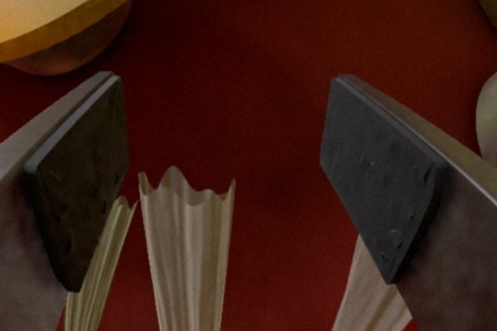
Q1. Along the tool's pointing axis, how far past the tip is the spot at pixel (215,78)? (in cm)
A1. About 7.1 centimeters along the axis.

